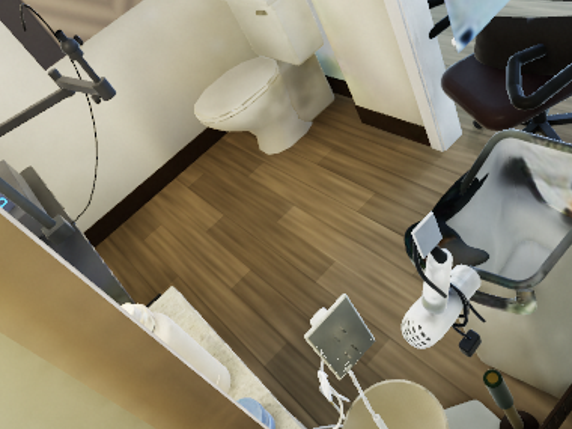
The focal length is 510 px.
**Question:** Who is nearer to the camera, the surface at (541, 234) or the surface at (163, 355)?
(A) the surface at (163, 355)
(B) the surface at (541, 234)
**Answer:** A

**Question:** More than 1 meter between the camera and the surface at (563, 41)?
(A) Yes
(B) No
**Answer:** A

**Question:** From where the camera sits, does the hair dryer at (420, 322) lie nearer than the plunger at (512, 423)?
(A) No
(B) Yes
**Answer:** B

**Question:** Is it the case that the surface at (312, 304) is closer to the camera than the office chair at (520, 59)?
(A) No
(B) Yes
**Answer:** A

